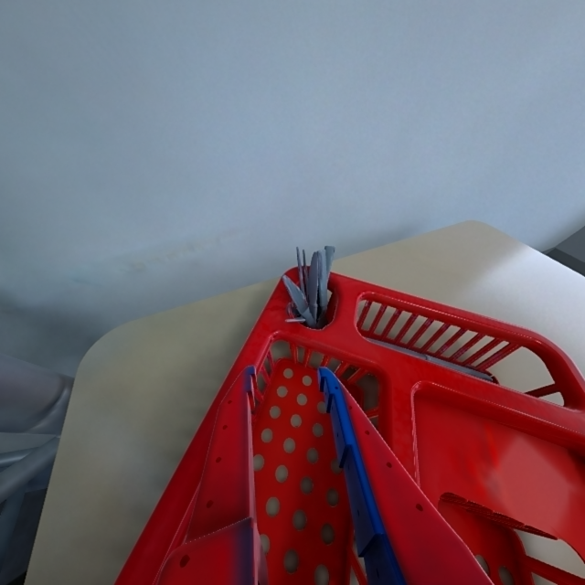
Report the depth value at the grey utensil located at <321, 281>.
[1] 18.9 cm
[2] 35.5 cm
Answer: [1]
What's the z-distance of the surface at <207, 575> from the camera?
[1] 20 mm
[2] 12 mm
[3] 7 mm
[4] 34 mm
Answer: [4]
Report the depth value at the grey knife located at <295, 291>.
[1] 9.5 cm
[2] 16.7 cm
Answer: [2]
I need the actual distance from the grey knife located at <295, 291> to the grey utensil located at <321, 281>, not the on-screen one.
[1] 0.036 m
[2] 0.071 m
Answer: [1]
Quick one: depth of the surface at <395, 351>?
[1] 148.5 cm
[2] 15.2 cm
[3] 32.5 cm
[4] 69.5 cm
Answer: [2]
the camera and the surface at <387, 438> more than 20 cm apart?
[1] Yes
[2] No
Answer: [2]
